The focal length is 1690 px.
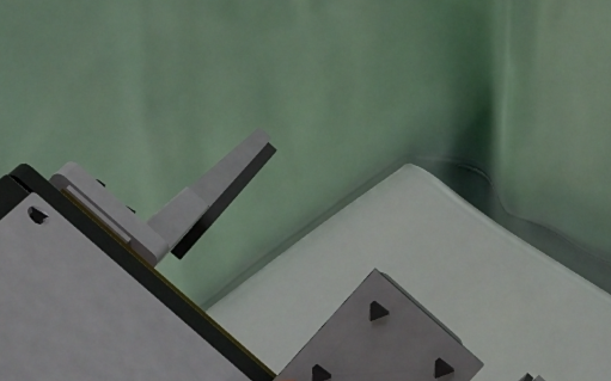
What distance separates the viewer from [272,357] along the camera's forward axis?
29.19 inches

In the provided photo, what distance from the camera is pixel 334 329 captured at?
1.020 feet

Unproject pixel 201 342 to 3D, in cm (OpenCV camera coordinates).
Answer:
(-2.0, 2.9, 32.0)

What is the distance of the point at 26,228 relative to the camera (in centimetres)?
31.2

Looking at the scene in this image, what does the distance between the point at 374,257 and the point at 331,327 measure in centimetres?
47.0

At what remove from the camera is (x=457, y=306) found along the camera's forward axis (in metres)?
0.755

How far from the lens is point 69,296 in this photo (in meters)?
0.307

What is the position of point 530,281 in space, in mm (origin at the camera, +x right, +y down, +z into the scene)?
(102, 41, 762)

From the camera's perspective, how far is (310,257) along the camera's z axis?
0.783m

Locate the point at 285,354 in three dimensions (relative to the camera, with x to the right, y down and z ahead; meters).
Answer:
(-0.009, 0.072, 0.742)

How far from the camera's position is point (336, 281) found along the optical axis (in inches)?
30.35

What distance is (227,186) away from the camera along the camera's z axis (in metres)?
0.387

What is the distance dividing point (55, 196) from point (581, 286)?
18.51 inches

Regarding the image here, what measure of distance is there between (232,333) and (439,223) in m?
0.114

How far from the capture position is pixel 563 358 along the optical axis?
729 millimetres

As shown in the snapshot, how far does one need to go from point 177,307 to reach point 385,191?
491 millimetres
